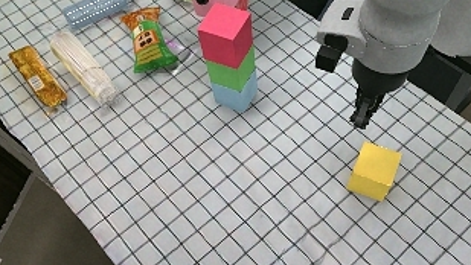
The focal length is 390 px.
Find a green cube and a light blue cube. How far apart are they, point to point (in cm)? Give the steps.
Green cube: at (217, 76), depth ≈ 77.4 cm
Light blue cube: at (241, 98), depth ≈ 80.0 cm
Gap in the image plane ≈ 5.9 cm
Depth gap = 80.0 − 77.4 = 2.6 cm
Total distance = √(gap in the image plane² + depth gap²) = √(5.9² + 2.6²) = 6.4 cm
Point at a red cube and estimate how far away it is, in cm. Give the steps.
Position in the image: (215, 37)
Opposite edges: (216, 63), (233, 7)
Size in pixels = √((233 − 216)² + (63 − 7)²) = 59 px
Physical size ≈ 10.0 cm
Depth = focal length × physical size / size in pixels = 390 × 10.0 / 59 = 66.1 cm
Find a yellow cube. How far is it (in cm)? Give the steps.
Position in the image: (369, 169)
Opposite edges: (365, 196), (382, 146)
Size in pixels = √((382 − 365)² + (196 − 146)²) = 53 px
Physical size ≈ 9.8 cm
Depth = focal length × physical size / size in pixels = 390 × 9.8 / 53 = 72.1 cm
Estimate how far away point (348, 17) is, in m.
0.470
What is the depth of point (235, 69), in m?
0.727
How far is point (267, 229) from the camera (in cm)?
72.5
